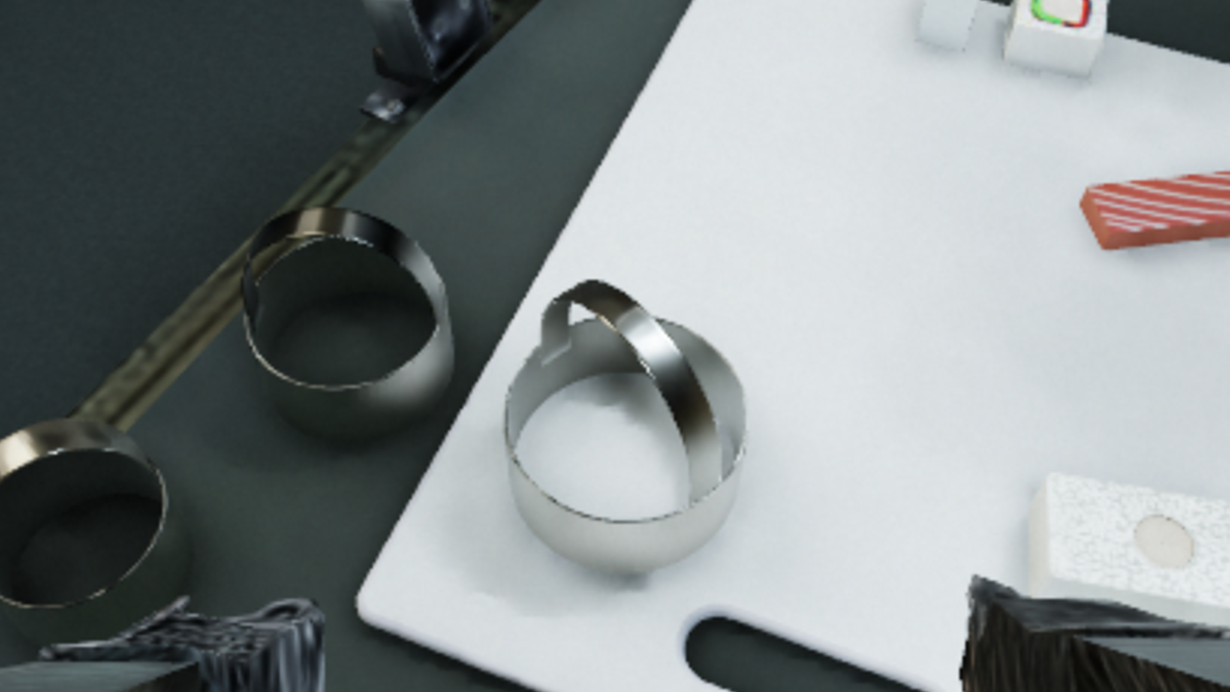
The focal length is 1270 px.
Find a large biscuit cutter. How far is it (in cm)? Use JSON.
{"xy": [557, 359], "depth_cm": 41.6}
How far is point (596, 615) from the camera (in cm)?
38.2
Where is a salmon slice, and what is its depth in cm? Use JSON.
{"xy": [1201, 215], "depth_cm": 47.6}
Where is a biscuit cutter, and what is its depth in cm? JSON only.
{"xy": [389, 410], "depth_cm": 41.5}
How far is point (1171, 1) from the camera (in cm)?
58.5
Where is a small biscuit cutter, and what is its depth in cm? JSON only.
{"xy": [13, 488], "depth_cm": 38.1}
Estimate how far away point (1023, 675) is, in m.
0.109
